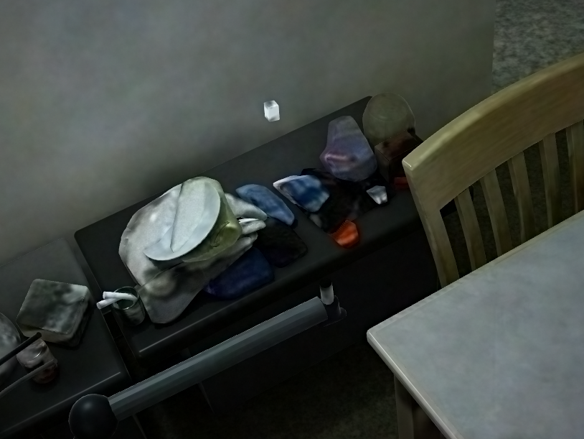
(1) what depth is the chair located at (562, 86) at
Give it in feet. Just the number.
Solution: 4.4
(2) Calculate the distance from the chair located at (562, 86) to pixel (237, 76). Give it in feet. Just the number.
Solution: 2.6
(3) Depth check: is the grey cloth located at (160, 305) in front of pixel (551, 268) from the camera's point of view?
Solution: no
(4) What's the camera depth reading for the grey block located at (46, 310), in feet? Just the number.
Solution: 5.5
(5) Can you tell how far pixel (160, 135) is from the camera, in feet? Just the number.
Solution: 6.2
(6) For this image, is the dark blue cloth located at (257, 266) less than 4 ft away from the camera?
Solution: no
